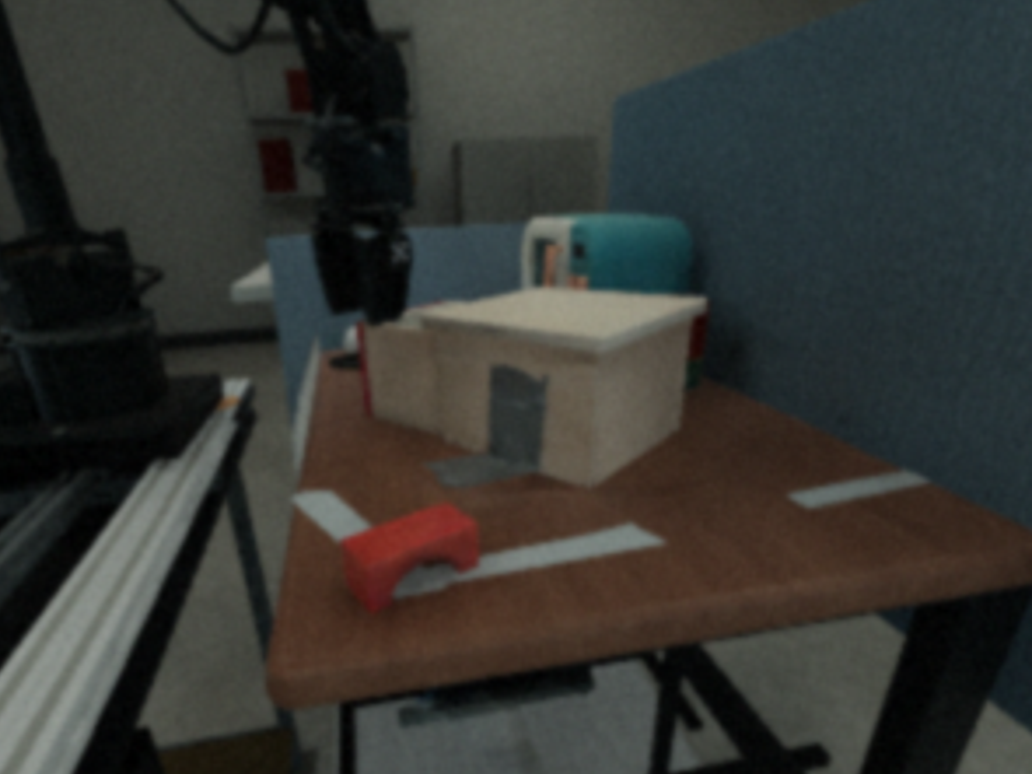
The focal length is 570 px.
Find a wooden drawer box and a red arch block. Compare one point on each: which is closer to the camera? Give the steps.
Wooden drawer box: pixel (613, 394), depth ≈ 35.4 cm
Red arch block: pixel (365, 558), depth ≈ 25.5 cm
Comparison: 25.5 < 35.4
Closer: red arch block
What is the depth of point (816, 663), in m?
1.078
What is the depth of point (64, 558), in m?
0.378
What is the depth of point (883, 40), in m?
0.357
